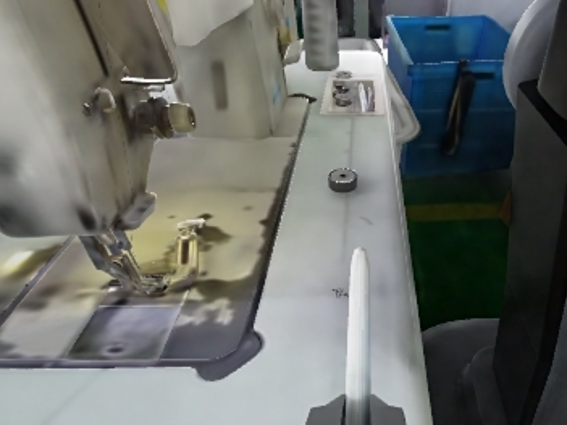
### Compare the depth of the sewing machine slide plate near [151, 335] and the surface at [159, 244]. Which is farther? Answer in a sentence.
Seen from the camera, of the sewing machine slide plate near [151, 335] and the surface at [159, 244] the further one is the surface at [159, 244].

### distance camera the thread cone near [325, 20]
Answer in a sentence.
The thread cone near [325, 20] is at a depth of 70.2 cm.

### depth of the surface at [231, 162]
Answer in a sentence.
The range from the camera to the surface at [231, 162] is 49.6 cm.

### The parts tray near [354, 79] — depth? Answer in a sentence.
The parts tray near [354, 79] has a depth from the camera of 69.5 cm.

